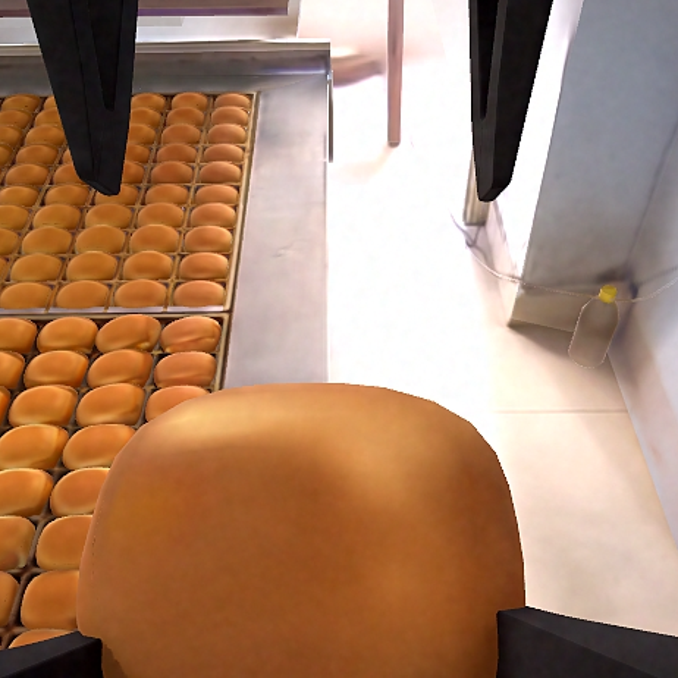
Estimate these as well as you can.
Report the depth value at point [113, 316]. Use centimetres. A rough figure will do. Write numbers in words.
seventy-eight centimetres

Of the golden loaf at [219, 241] and point [267, 463], which lies nearer to the camera?
point [267, 463]

what's the real distance point [190, 207] to the golden loaf at [219, 241]
Use centimetres. A rough figure will do. Write numbers in words.
nine centimetres

What's the camera's distance to the gridded baking mould at [22, 580], in centimetres? A rough figure will do. Write numbers in words.
fifty-eight centimetres

Which object, point [190, 207] or point [121, 115], has more distance to the camera?
point [190, 207]

Between the gridded baking mould at [22, 580] and point [267, 463], what's the distance, in centimetres? A rough figure will do. Write numbers in words.
fifty-eight centimetres

